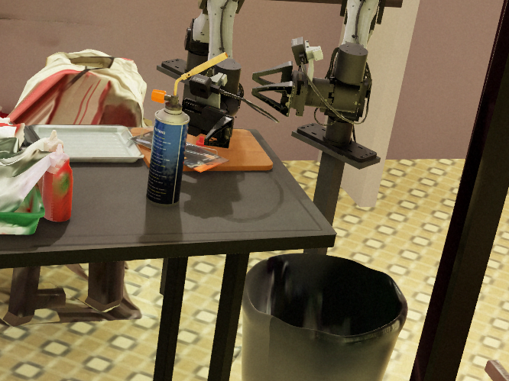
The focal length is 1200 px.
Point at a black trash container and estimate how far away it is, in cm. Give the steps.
Location: (327, 360)
Endpoints: (241, 347), (385, 371)
Apparent size = √((385 − 241)² + (371 − 347)²) = 146 px
Real size ≈ 33.1 cm
Depth = focal length × real size ÷ apparent size = 1200 × 33.1 ÷ 146 = 272.1 cm
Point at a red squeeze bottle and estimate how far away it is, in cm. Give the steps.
Location: (54, 211)
Endpoints: (55, 221), (59, 157)
Apparent size = √((59 − 55)² + (221 − 157)²) = 64 px
Real size ≈ 12.4 cm
Depth = focal length × real size ÷ apparent size = 1200 × 12.4 ÷ 64 = 232.5 cm
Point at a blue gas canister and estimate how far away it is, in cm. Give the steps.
Location: (160, 187)
Endpoints: (161, 206), (172, 110)
Apparent size = √((172 − 161)² + (206 − 110)²) = 97 px
Real size ≈ 19.7 cm
Depth = focal length × real size ÷ apparent size = 1200 × 19.7 ÷ 97 = 243.7 cm
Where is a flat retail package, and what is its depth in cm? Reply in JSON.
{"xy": [192, 154], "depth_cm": 260.1}
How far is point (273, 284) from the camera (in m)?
2.858
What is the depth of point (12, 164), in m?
2.216
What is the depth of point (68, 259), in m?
2.188
